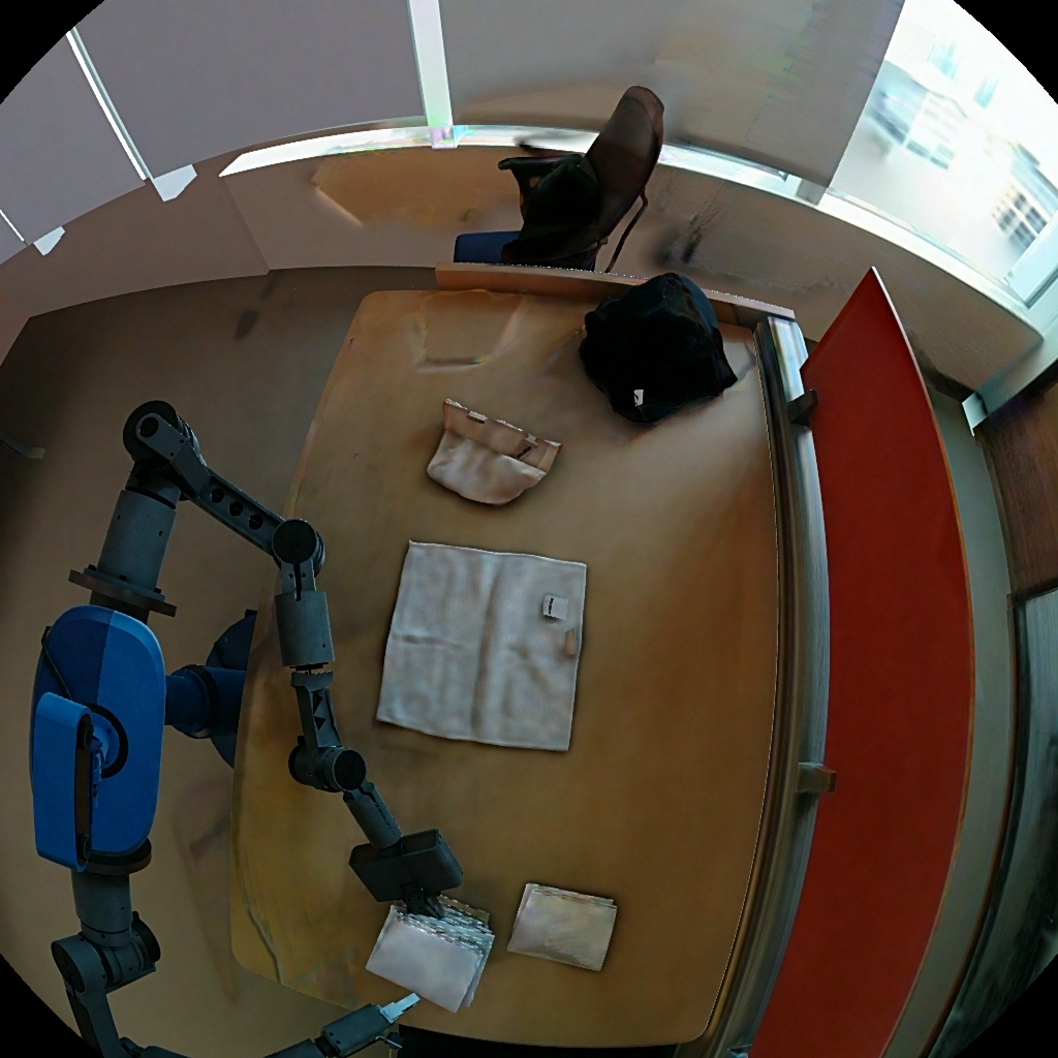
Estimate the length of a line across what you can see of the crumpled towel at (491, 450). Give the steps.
Physical span ≈ 14.6 cm
Endpoints: (472, 499), (504, 421)
Span in pixels = √((504 − 472)² + (499 − 421)²) = 84 px
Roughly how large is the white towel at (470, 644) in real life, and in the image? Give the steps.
Physical span ≈ 30.4 cm
Endpoints: (388, 634), (578, 658)
Span in pixels = √((578 − 388)² + (658 − 634)²) = 192 px
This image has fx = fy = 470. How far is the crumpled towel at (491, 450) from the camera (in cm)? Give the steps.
Depth = focal length × physical span / span in pixels = 470 × 14.6 / 84 = 81.7 cm
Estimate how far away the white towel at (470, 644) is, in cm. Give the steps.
Depth = focal length × physical span / span in pixels = 470 × 30.4 / 192 = 74.4 cm
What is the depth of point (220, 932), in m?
1.031
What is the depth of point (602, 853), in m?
0.606
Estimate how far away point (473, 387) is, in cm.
88.4
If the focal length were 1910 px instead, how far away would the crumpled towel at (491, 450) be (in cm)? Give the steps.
Depth = focal length × physical span / span in pixels = 1910 × 14.6 / 84 = 332.0 cm
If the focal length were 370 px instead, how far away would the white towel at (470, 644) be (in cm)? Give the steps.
Depth = focal length × physical span / span in pixels = 370 × 30.4 / 192 = 58.6 cm
